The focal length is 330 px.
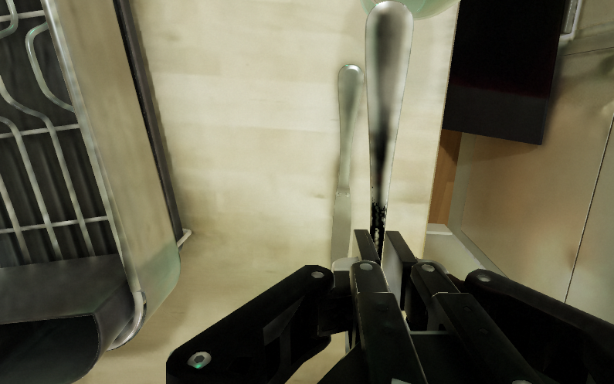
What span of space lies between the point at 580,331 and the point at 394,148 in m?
0.093

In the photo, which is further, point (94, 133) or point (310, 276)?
point (94, 133)

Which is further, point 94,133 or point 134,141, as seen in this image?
point 134,141

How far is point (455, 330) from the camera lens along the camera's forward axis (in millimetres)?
85

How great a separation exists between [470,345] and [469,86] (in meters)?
1.054

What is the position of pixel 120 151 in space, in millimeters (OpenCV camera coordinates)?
(-134, -31, 249)

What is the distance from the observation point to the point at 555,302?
10.0 centimetres

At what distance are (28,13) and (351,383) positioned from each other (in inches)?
13.93

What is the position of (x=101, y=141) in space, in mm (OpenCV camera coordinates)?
(-137, -35, 231)

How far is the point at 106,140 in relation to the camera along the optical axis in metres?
0.236

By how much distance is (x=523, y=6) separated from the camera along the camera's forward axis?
750 mm

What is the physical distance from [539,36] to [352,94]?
0.693 meters

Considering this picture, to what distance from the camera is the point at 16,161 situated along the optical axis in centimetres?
33.7

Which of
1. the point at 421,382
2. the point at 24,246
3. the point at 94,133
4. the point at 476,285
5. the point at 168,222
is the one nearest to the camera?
the point at 421,382

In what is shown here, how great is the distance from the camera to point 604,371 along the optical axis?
7.9 centimetres

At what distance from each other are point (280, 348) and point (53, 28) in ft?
0.750

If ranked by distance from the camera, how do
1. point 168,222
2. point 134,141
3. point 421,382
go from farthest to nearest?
point 168,222, point 134,141, point 421,382

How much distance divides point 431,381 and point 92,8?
0.293 m

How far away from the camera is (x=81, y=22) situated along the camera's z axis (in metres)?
0.223

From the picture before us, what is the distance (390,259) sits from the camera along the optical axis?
152 mm

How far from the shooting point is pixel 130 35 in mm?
291

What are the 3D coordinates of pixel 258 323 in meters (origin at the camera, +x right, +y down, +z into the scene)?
(-0.012, 0.035, 0.091)

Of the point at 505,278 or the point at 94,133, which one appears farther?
the point at 94,133
